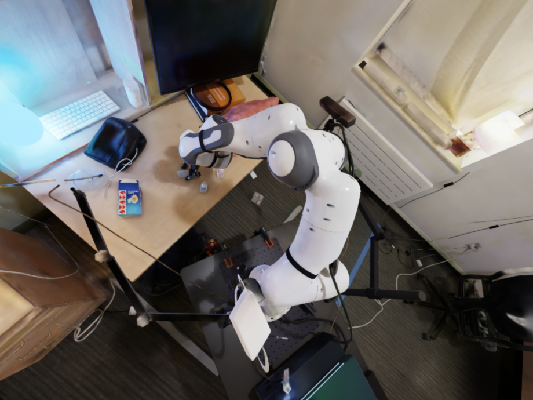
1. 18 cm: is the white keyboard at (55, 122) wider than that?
nope
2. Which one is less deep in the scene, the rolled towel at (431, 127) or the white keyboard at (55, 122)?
the white keyboard
